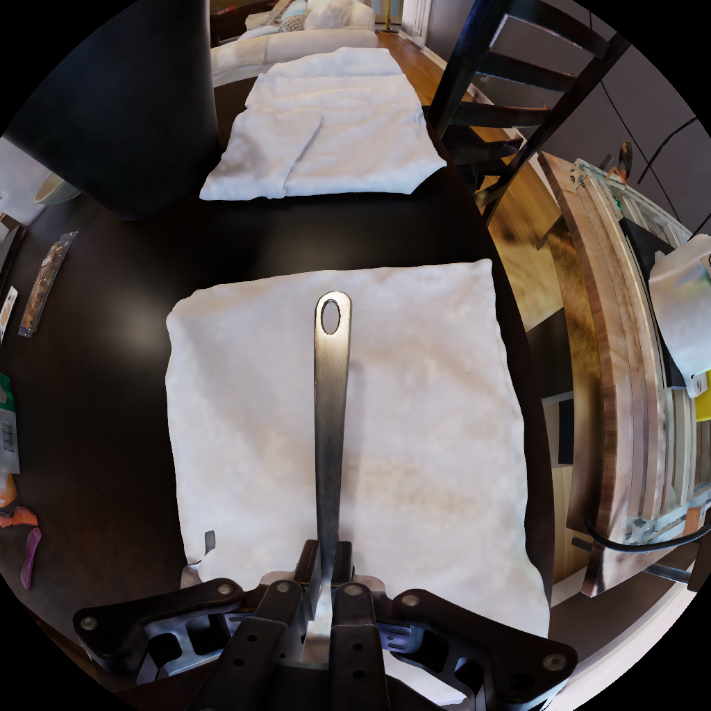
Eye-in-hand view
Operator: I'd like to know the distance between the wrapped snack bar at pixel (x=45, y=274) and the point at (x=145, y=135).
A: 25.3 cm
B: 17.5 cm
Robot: A
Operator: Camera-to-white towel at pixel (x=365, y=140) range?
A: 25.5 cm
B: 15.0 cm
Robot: A
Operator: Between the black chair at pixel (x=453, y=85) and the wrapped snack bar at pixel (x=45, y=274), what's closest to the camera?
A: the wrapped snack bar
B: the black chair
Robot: A
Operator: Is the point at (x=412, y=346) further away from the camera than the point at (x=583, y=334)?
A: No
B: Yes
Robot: A
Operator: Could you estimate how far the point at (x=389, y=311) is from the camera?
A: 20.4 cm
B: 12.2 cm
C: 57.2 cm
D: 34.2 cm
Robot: A
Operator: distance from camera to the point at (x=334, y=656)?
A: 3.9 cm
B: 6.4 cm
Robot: A
